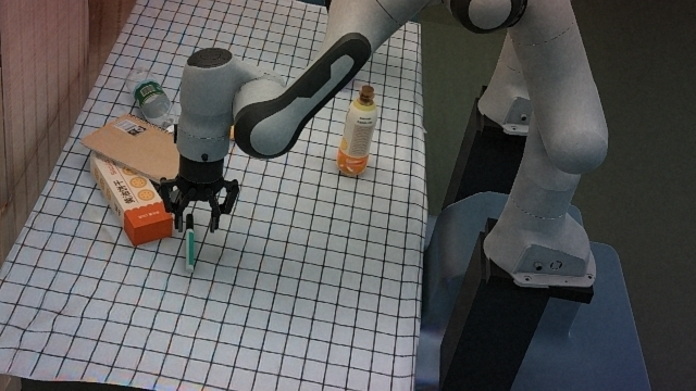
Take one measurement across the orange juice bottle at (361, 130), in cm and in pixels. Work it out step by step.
Real size ~ 6.1 cm
Edge pixels: (344, 127), (374, 133)
Size in pixels = sqrt((374 - 344)**2 + (133 - 127)**2) = 31 px
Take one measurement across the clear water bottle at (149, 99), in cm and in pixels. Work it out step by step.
Real size ~ 5.9 cm
Edge pixels: (139, 106), (163, 90)
Size in pixels = sqrt((163 - 139)**2 + (106 - 90)**2) = 29 px
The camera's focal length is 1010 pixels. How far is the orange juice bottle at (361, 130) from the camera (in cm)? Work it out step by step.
Depth = focal length * real size / size in pixels = 1010 * 6.1 / 31 = 198.7 cm
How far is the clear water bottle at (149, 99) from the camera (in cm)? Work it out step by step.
Depth = focal length * real size / size in pixels = 1010 * 5.9 / 29 = 205.5 cm
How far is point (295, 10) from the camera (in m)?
2.61
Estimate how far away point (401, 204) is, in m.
2.08
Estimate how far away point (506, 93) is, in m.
2.29
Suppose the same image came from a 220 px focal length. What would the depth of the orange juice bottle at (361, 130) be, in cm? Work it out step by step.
Depth = focal length * real size / size in pixels = 220 * 6.1 / 31 = 43.3 cm
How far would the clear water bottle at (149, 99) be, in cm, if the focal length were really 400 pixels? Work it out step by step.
Depth = focal length * real size / size in pixels = 400 * 5.9 / 29 = 81.4 cm
